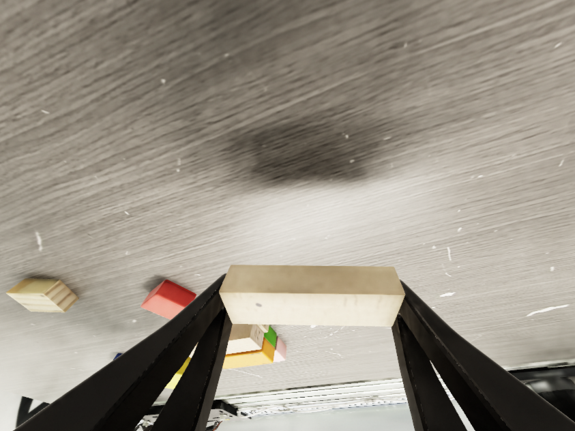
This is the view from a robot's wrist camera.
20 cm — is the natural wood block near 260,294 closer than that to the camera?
yes

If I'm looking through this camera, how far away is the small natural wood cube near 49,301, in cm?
I'd estimate 20.7 cm.

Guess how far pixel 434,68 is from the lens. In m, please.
Looks like 0.082 m.

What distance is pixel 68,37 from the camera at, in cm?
Estimated at 9.8 cm.

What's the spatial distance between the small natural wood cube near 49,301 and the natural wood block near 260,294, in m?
About 0.227 m apart.

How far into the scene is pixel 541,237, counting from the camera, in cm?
Somewhere near 12.6 cm.

